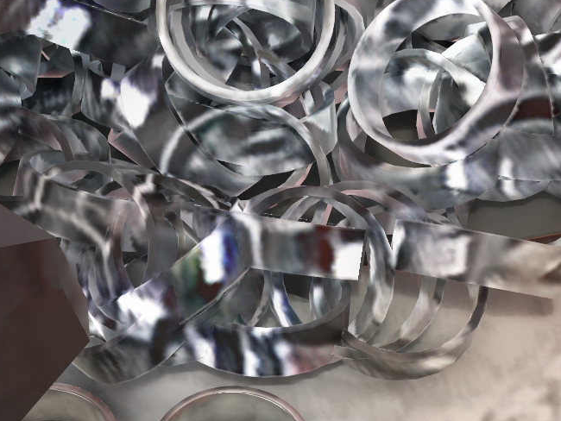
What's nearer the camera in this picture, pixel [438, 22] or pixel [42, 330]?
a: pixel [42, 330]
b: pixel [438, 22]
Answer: a
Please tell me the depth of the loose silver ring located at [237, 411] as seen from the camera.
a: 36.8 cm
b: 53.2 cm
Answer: a
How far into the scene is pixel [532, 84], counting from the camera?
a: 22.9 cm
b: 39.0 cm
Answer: b
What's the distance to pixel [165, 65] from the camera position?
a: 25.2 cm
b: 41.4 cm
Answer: b
